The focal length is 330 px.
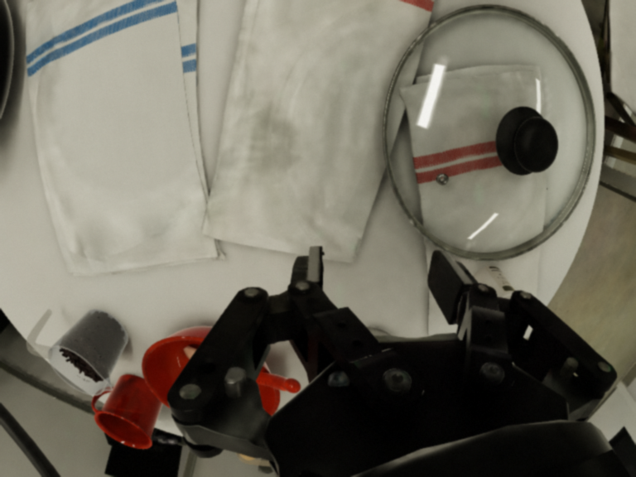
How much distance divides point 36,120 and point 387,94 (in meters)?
0.35

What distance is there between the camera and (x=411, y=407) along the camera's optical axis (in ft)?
0.21

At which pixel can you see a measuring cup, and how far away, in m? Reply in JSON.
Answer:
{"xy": [111, 337], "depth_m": 0.323}

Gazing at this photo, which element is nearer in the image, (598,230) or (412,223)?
(412,223)

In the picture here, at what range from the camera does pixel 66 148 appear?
0.26 m

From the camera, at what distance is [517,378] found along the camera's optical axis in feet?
0.25

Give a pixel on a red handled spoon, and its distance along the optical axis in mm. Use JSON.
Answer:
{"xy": [292, 384], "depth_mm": 259}

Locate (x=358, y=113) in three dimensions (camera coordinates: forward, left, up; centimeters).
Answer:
(24.4, -3.2, 9.8)

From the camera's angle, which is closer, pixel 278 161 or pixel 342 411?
pixel 342 411

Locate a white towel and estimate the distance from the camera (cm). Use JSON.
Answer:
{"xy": [130, 62], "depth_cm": 22.8}

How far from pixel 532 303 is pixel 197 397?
0.402ft

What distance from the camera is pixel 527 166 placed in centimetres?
21.6

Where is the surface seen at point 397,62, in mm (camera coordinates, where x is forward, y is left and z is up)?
(229, -64, 140)

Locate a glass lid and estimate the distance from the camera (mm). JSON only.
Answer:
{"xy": [469, 185], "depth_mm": 248}

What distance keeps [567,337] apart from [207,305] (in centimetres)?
32.9

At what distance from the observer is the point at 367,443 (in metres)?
0.06

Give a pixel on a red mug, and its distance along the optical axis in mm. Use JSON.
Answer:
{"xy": [124, 406], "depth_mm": 341}

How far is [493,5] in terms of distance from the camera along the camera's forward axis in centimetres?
19.9

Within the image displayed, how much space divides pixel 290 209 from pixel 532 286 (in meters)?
0.29

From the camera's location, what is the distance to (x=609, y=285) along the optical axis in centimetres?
122.3

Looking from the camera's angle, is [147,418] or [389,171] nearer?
[389,171]

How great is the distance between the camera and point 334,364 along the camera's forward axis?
0.09 meters
